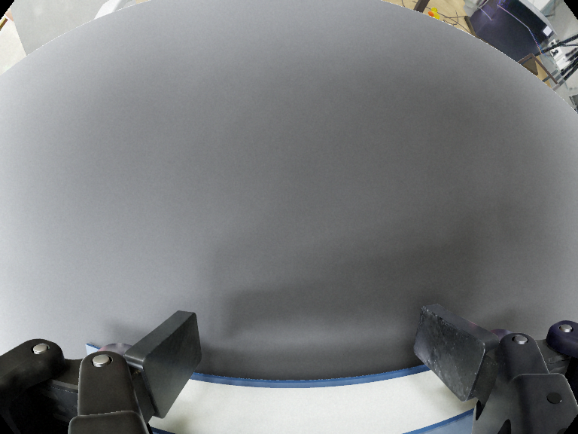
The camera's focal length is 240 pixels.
i need the depth for the spot at pixel <274, 0>
Options: 0.062 meters | 0.202 meters | 0.112 meters
=> 0.112 meters
Find which of the spot at pixel <534, 293> and the spot at pixel <365, 417> lies farther from the camera.
Options: the spot at pixel <365, 417> | the spot at pixel <534, 293>
=> the spot at pixel <534, 293>
How far off is the spot at pixel <26, 281> from whoever took this picture?
Options: 0.362 meters | 0.089 meters | 0.180 meters
=> 0.089 meters
Tell me the distance from the viewpoint to the spot at pixel <403, 20>.
Options: 0.112 meters | 1.151 meters | 0.243 meters | 0.529 meters
=> 0.112 meters
Tell me the distance between the spot at pixel <26, 281> and the spot at pixel <365, 417>.
Options: 0.211 meters | 0.367 meters | 0.069 meters | 0.121 meters
=> 0.211 meters
Along the viewing direction, how far away is the spot at pixel <384, 198>?
Options: 0.205 meters | 0.097 meters
=> 0.097 meters
Now find how far the spot at pixel <196, 66> is from the spot at pixel <534, 293>.
Options: 0.497 meters | 0.245 meters | 0.060 meters | 0.121 meters
=> 0.245 meters
Could you estimate how far the spot at pixel <196, 66> is from the camera?
Options: 0.063 meters | 0.105 meters
=> 0.105 meters
